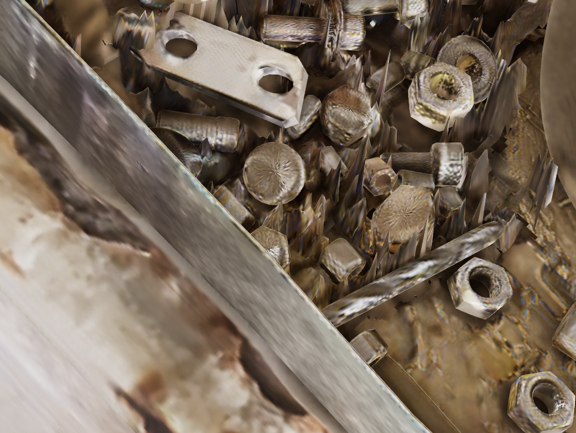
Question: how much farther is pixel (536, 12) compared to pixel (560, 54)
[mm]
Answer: 60

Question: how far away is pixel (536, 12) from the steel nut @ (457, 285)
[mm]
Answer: 90

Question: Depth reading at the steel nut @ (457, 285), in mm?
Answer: 275

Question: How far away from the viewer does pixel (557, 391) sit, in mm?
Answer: 264

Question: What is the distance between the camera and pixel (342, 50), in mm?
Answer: 302

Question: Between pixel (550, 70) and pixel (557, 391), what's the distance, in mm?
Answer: 76

